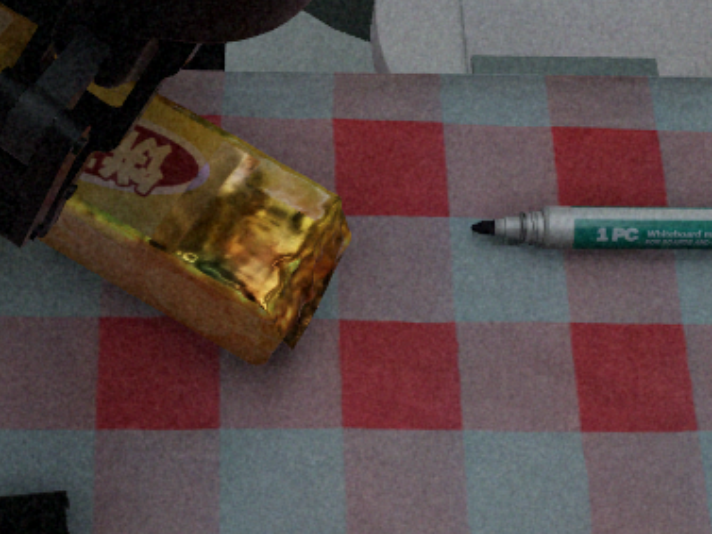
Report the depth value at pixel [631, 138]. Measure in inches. 24.3
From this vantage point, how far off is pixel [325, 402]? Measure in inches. 21.9
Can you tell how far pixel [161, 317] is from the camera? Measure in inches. 22.3
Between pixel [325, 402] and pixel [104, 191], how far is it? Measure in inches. 4.0
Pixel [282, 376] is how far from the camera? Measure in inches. 22.0
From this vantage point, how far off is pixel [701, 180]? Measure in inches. 24.1
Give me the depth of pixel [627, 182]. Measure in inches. 24.0
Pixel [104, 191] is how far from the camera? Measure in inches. 21.0
